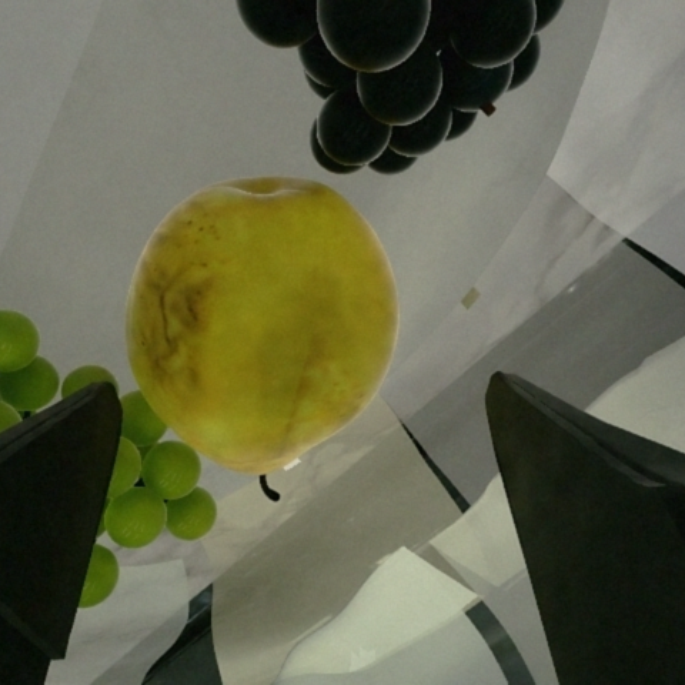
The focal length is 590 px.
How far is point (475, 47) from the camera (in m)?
0.120
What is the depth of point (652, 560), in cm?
8.0
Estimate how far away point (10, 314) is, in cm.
17.1
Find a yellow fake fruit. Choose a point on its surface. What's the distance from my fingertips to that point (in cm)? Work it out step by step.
Where the fingertips would meet: at (304, 365), depth ~ 14.5 cm
Yellow fake fruit: at (216, 356), depth ~ 13.3 cm
Forward = object depth - fingertip depth = 13.3 - 14.5 = -1.2 cm
Right of the fingertips ~ -1.9 cm
Down from the fingertips ~ -0.2 cm
Total distance = sqrt(forward**2 + right**2 + down**2) = sqrt((-1.2)**2 + (-1.9)**2 + (-0.2)**2) = 2.3 cm
